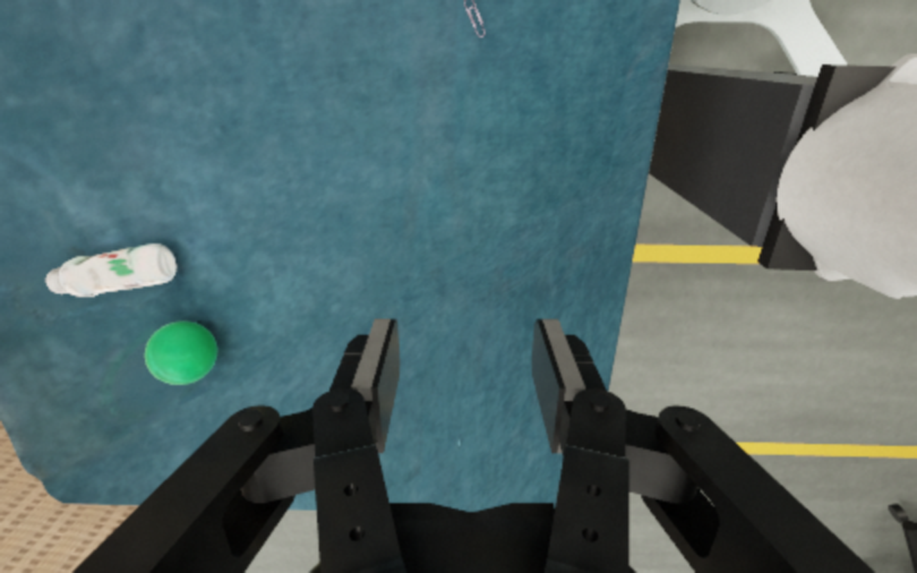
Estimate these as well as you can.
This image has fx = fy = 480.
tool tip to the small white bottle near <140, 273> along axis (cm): 27
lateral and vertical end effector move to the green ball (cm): 25 to the left / 18 down
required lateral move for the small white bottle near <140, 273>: left
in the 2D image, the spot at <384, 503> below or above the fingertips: below
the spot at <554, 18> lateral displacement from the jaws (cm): 7 to the right
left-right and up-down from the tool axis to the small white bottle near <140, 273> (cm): 29 to the left / 10 down
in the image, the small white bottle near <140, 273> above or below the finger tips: above
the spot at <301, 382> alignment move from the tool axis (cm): 18 to the left / 24 down
